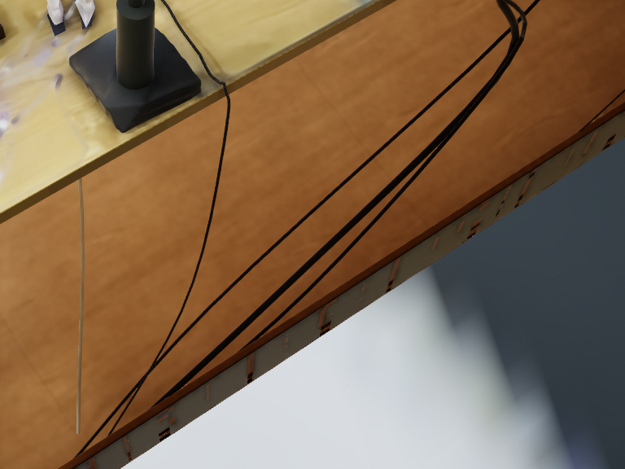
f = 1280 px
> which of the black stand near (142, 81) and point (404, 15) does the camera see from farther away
It would be point (404, 15).
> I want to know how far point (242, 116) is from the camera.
It's roughly 6.7 feet from the lens.
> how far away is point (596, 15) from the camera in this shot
That's 7.1 feet.
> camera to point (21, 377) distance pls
6.1 feet.
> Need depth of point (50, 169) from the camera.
I'd estimate 3.6 feet.
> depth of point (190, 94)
3.7 feet, roughly.
